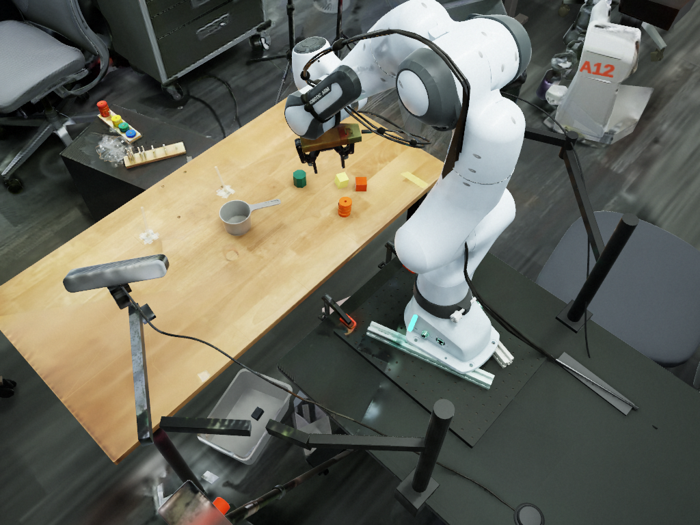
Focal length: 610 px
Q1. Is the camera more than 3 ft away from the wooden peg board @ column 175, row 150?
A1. Yes.

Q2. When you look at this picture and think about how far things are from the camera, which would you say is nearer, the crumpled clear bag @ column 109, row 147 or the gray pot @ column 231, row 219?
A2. The gray pot.

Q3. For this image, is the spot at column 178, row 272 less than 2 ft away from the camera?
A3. No.

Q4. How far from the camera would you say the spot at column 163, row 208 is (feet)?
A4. 5.7 ft.

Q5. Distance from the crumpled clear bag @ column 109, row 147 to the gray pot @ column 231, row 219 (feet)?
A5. 2.5 ft.

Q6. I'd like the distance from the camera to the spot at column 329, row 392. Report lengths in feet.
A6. 4.4 ft.

